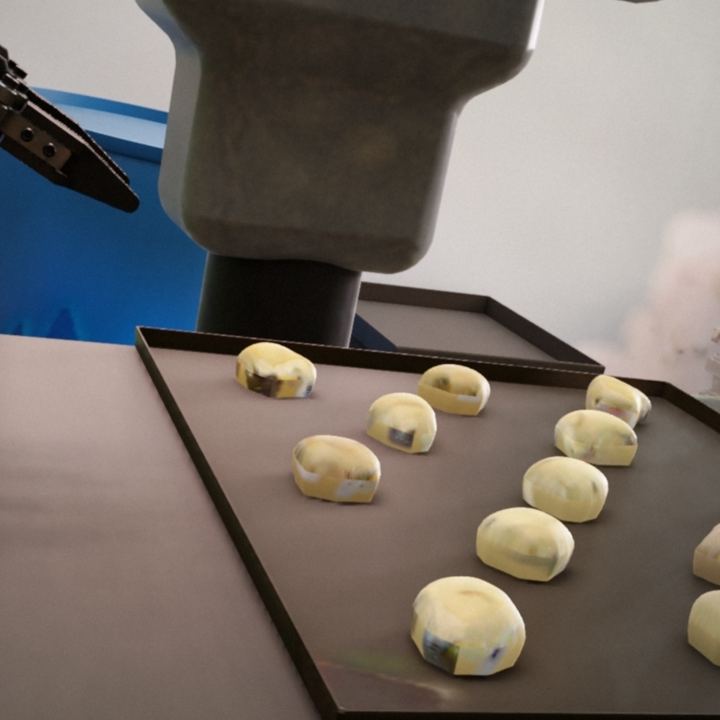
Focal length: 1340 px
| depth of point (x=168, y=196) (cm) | 106 |
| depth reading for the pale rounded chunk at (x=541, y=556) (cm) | 58 |
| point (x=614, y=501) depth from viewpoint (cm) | 71 |
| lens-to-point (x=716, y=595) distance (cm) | 54 |
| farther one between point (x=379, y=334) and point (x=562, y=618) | point (x=379, y=334) |
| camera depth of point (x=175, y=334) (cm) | 84 |
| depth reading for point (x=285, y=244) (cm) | 103 |
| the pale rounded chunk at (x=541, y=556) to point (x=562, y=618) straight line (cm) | 4 |
